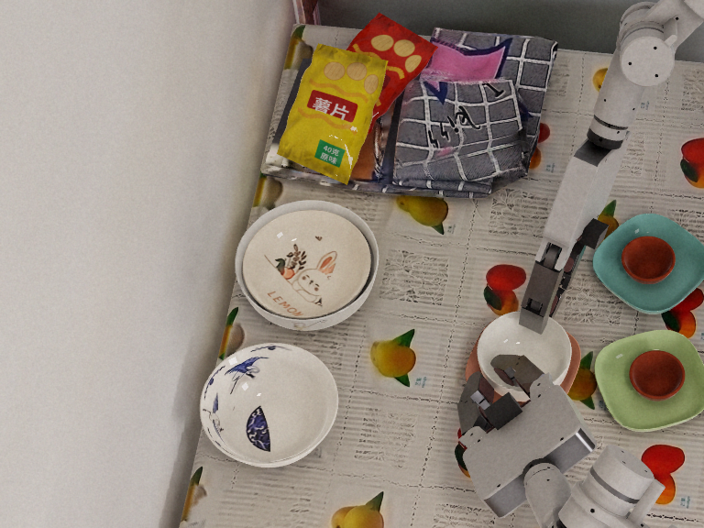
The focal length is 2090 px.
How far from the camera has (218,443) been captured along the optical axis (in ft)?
9.008

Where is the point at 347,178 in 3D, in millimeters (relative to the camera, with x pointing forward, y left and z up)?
(3023, 6, 124)

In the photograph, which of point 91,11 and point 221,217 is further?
point 221,217

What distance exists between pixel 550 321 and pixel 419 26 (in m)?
0.741

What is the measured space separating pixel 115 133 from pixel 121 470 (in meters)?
0.447

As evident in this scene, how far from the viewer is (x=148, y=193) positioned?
255.2 centimetres

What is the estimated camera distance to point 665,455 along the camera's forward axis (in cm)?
277.6

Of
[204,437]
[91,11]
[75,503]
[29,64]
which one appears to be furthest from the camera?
[204,437]

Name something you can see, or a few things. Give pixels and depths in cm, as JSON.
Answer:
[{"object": "small reddish-brown bowl", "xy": [649, 267], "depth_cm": 292.9}, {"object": "large white bowl", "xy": [284, 322], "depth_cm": 286.4}, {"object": "yellow chip bag", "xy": [326, 122], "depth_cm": 300.2}]

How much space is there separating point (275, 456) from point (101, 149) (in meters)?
0.621

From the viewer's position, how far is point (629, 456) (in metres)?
2.381

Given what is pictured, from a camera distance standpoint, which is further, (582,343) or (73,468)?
(582,343)

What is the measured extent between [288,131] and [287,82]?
177mm

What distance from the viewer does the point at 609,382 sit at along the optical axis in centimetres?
283.7

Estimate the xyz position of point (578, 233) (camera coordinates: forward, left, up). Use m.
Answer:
(2.719, -0.295, 0.040)

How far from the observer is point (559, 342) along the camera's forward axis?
2.839 m

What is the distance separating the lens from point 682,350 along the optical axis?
112.01 inches

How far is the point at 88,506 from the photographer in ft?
8.045
